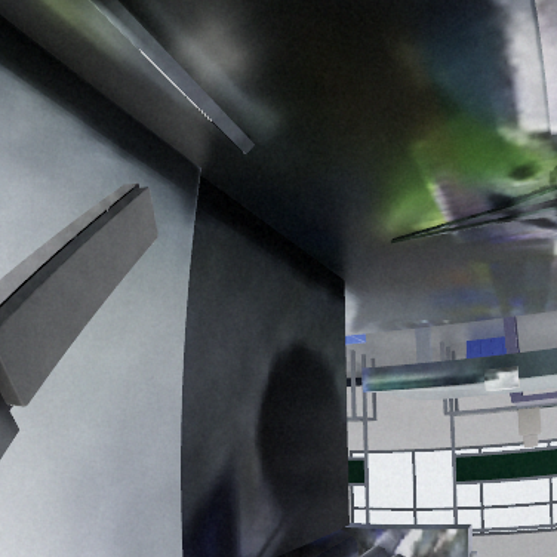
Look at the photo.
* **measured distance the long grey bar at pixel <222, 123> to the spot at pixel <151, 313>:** 7.9 centimetres
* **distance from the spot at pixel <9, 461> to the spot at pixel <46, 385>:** 2.7 centimetres
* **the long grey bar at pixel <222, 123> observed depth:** 18.6 centimetres
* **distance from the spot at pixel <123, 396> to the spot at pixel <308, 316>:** 17.3 centimetres
